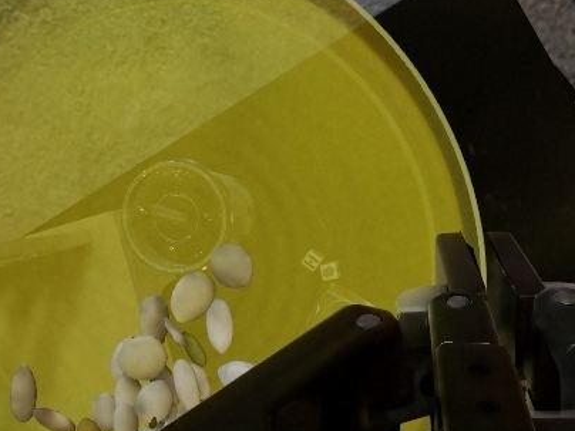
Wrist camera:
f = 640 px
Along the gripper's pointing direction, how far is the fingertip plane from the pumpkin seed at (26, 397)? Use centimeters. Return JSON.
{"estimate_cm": 1.2}

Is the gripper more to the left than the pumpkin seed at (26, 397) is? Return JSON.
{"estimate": false}

